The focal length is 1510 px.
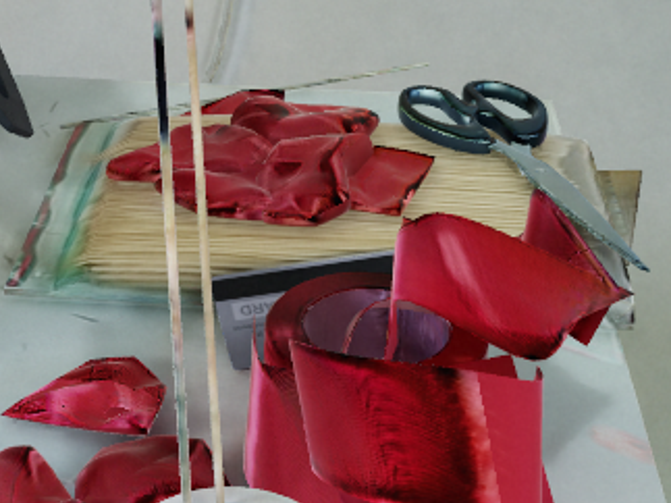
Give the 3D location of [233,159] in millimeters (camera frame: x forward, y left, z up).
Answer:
(647, 44, 40)

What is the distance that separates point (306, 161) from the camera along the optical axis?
646 mm

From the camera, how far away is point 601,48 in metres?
1.278

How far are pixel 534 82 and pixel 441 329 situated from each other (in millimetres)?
805

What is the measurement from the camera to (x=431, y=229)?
0.479m

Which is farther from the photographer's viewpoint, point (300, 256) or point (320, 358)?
point (300, 256)

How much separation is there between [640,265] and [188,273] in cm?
17.8

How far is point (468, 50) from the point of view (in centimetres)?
128.9

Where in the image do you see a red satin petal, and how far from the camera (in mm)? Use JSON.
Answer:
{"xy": [119, 389], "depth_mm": 538}

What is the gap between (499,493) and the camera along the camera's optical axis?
1.372 ft

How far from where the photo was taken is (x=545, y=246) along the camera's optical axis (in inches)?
19.83

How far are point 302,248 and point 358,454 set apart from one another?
19.7 cm

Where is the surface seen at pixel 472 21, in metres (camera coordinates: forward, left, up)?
(1.277, -0.116, 0.195)

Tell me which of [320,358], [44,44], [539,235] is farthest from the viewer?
[44,44]

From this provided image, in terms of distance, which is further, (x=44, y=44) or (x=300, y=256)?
(x=44, y=44)

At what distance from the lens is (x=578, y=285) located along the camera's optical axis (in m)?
0.489

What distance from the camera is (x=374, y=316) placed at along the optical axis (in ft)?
1.767

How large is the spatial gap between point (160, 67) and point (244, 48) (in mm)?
999

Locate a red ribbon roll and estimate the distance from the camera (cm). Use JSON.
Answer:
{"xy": [416, 395], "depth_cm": 41.3}

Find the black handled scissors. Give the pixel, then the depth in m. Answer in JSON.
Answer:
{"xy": [453, 138], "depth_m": 0.687}
